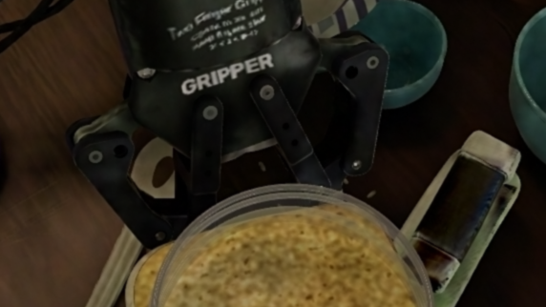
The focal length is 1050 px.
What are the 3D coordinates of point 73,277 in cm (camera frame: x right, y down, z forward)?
(-9.5, 6.0, 50.0)

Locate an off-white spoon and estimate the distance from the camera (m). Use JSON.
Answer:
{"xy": [103, 296], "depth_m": 0.491}

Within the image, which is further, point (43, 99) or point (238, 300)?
point (43, 99)

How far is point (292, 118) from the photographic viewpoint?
435 millimetres

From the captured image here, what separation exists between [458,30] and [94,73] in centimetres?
20.2

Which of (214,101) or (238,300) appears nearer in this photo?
(238,300)

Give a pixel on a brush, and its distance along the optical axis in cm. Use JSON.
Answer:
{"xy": [446, 255], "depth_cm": 43.9}

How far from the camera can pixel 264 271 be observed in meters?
0.370

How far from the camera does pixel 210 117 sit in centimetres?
42.2

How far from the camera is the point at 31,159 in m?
0.535

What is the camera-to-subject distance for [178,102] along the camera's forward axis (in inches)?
16.60

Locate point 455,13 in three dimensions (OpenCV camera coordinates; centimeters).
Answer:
(10.2, -7.8, 59.0)

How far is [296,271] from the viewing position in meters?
0.372

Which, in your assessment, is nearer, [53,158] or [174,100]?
[174,100]

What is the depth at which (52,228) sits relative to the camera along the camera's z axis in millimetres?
514

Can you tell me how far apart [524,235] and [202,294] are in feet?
0.694

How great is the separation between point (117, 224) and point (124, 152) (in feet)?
0.334

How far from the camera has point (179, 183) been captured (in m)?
0.461

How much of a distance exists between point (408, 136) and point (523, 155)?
5.9 cm
